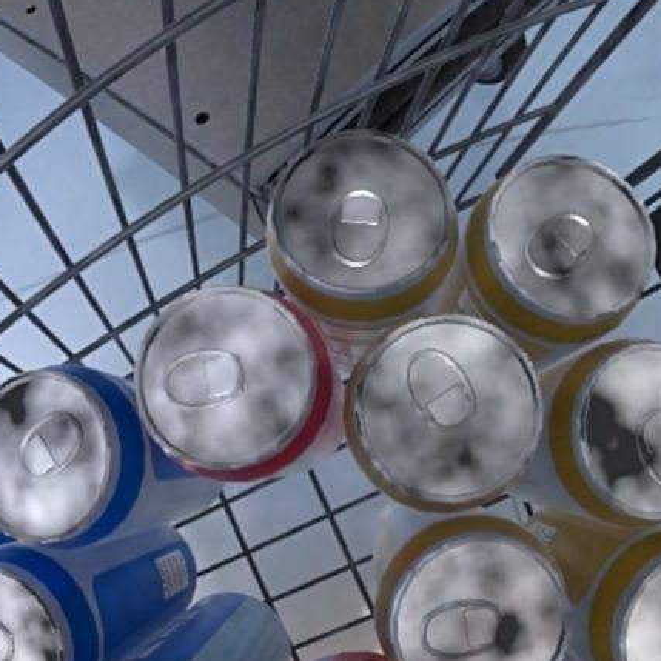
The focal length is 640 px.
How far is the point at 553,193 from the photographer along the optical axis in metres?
0.19

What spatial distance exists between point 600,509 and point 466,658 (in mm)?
63

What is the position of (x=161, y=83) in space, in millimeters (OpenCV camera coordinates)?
(-114, -171, 405)

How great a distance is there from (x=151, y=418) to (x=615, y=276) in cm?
15.0

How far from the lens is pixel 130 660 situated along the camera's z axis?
0.659ft

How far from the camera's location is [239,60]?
404mm

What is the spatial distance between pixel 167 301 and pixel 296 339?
11.5 cm

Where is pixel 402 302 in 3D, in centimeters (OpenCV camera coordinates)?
(2.2, -0.9, 19.8)

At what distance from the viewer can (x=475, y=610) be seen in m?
0.17

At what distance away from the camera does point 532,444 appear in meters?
0.17

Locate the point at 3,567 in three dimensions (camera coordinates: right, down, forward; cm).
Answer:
(-11.0, 7.3, 18.2)

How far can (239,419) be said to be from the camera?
18.5cm

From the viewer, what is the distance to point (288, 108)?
1.289 ft

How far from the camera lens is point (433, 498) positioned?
6.82 inches

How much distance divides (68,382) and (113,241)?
0.175 ft

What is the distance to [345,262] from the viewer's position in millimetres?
190

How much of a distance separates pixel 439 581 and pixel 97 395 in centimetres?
12.1
